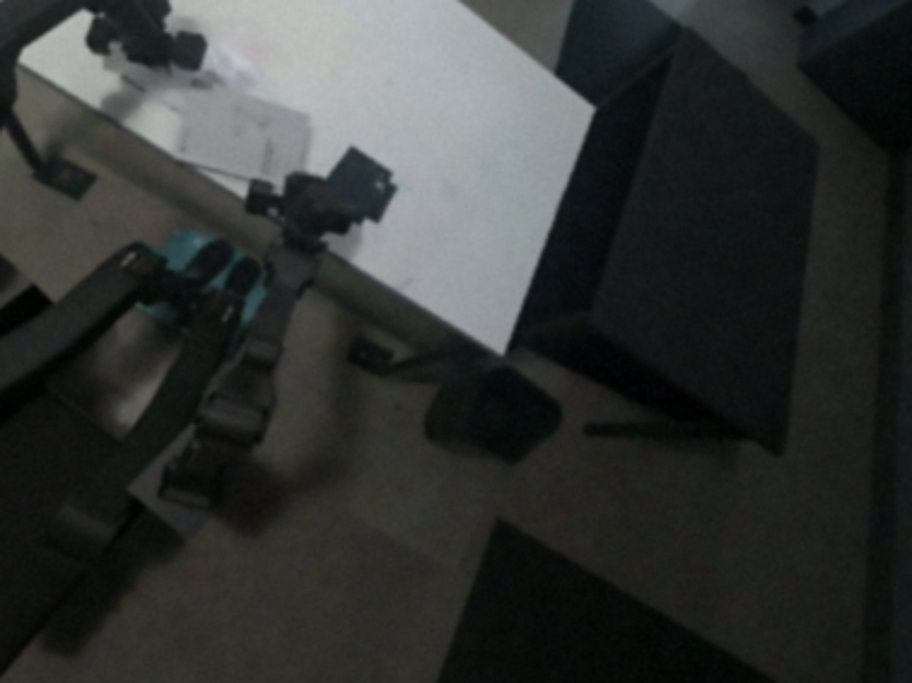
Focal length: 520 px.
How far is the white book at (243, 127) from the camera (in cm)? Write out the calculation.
True size ≈ 15.5 cm
Opposite edges: (231, 176), (252, 96)
Apparent size = √((252 − 231)² + (176 − 96)²) = 83 px
Distance = focal length × true size ÷ apparent size = 520 × 15.5 ÷ 83 = 97.1 cm
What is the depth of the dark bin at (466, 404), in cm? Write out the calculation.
True size ≈ 35.3 cm
Opposite edges: (446, 384), (532, 451)
Apparent size = √((532 − 446)² + (451 − 384)²) = 109 px
Distance = focal length × true size ÷ apparent size = 520 × 35.3 ÷ 109 = 168.4 cm
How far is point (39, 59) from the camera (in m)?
0.881
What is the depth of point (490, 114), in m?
1.264
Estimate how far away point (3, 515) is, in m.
0.929
